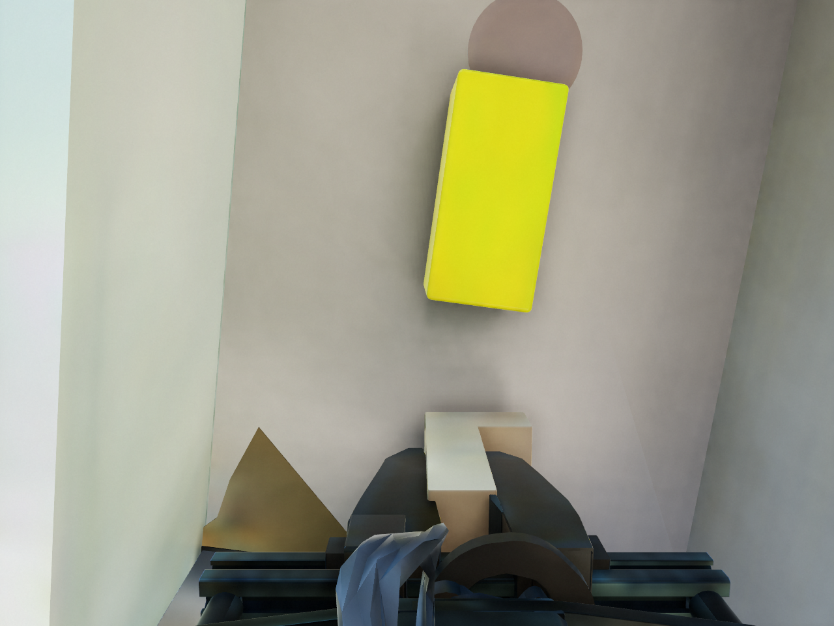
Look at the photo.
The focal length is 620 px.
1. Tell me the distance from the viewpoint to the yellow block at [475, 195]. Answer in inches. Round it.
6 inches
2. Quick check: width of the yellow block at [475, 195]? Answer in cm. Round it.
3 centimetres
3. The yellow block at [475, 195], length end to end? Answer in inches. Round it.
2 inches
